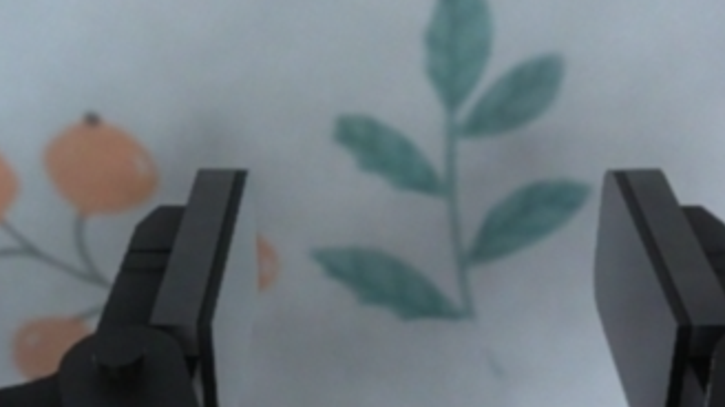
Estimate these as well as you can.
### depth of pixel (158, 197)
About 21.0 cm from the camera.

### Check: pixel (250, 388) nearer than 30 cm to camera?
yes

### Camera-to-pixel (191, 153) range?
Somewhere near 20.6 cm.

